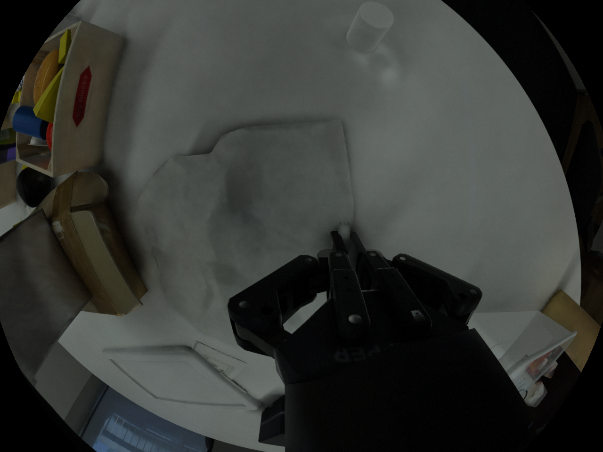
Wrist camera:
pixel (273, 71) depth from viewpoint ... 13 centimeters.
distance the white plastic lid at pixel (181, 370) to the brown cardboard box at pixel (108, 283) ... 21 centimeters.
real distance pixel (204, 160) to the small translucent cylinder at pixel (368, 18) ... 15 centimeters.
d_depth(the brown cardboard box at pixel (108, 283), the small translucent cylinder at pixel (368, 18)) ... 6 centimeters.
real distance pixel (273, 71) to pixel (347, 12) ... 8 centimeters.
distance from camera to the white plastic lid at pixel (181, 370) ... 26 centimeters.
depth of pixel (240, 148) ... 14 centimeters.
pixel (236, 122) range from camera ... 14 centimeters.
